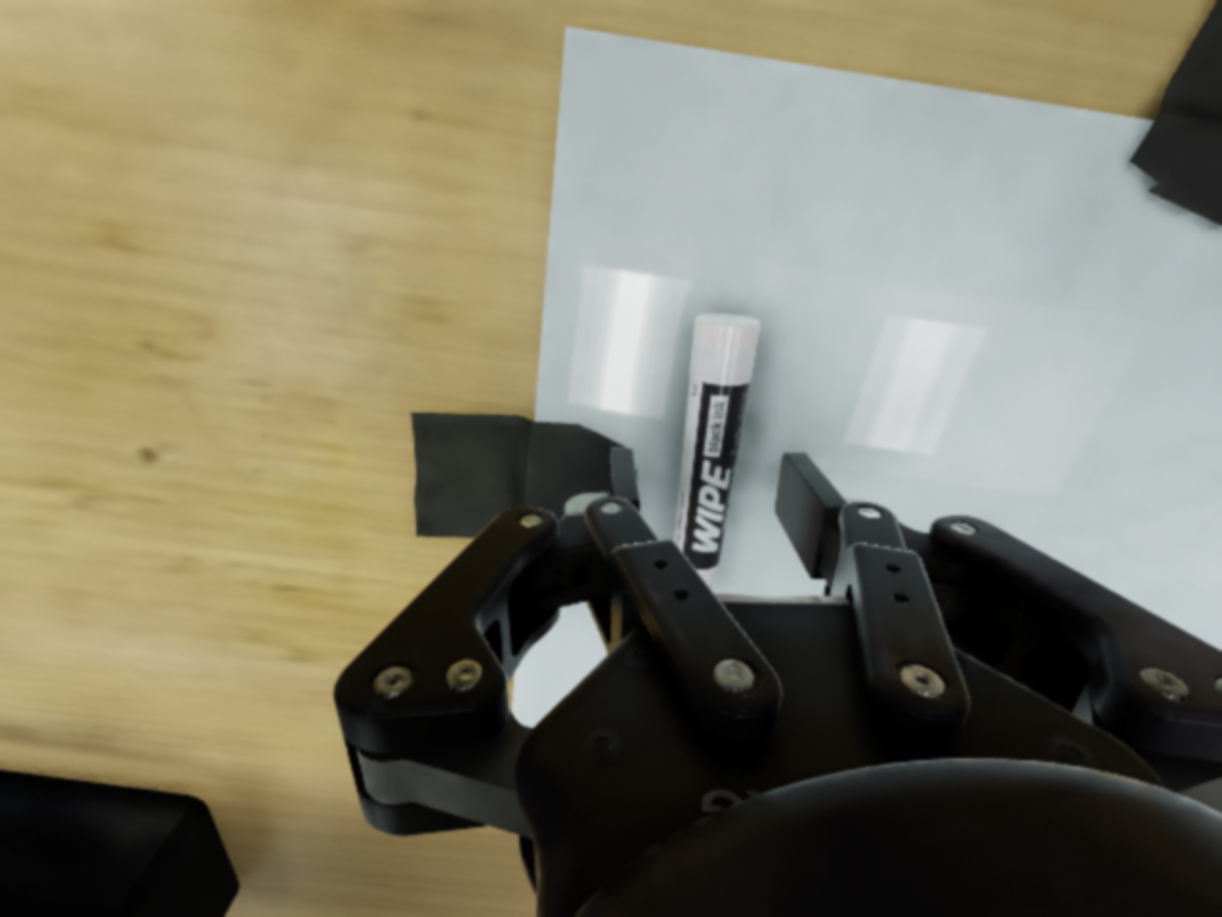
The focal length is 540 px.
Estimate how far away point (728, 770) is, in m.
0.068
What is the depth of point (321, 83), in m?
0.144
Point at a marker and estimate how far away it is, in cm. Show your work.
Pixel: (699, 535)
Endpoints: (681, 445), (738, 453)
Size in pixels = √((738 − 681)² + (453 − 445)²) = 58 px
Physical size ≈ 1.8 cm
Distance = focal length × physical size ÷ size in pixels = 540 × 1.8 ÷ 58 = 16.8 cm
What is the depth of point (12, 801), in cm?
24.2
